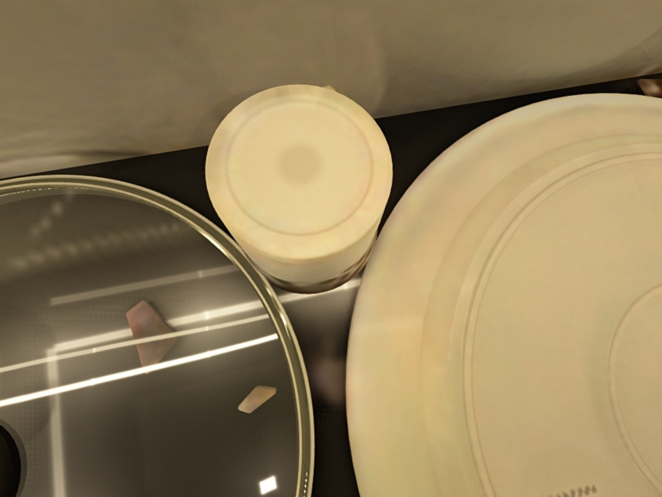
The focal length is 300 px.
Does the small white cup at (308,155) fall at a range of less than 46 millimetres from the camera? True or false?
False.
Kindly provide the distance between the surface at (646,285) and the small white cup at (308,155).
Around 159 millimetres.
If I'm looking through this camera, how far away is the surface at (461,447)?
Around 116 millimetres.
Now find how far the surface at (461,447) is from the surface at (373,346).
Around 49 millimetres.
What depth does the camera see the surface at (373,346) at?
Around 133 millimetres.
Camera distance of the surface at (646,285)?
Around 131 millimetres.
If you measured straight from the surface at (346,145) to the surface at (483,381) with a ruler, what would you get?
Around 107 millimetres.
